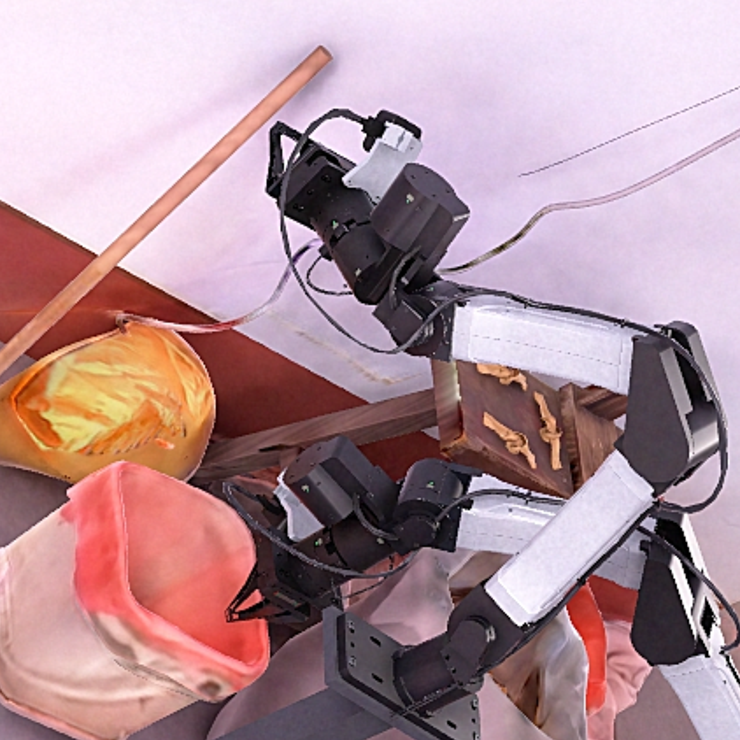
Work out how far the spot at 162,197 is from the camera's viewpoint. Answer in feet. Reply in plain English. -> Looking through the camera, the spot at 162,197 is about 13.5 ft away.
Estimate the camera's range to the spot at 619,542. Answer in feet. Reply in plain English. -> The camera sees the spot at 619,542 at a depth of 12.7 ft.
Judge whether the wooden stick @ 235,132 lies more than 7 ft away from the camera. Answer yes or no. -> yes
For this image, determine the depth of the square bin @ 100,637. Answer in feet. Reply in plain English. -> The square bin @ 100,637 appears at a camera distance of 13.3 ft.
